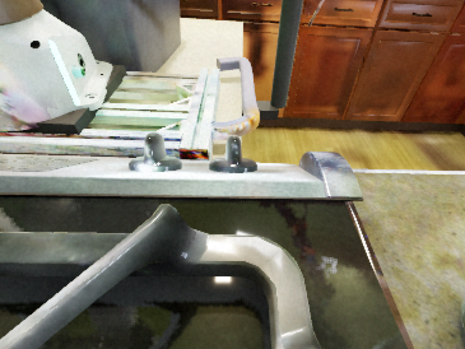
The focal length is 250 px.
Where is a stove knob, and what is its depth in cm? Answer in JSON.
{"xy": [235, 149], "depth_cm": 21.1}
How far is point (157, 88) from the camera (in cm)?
46.3
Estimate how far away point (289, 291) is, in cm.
10.9
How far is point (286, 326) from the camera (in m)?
0.099
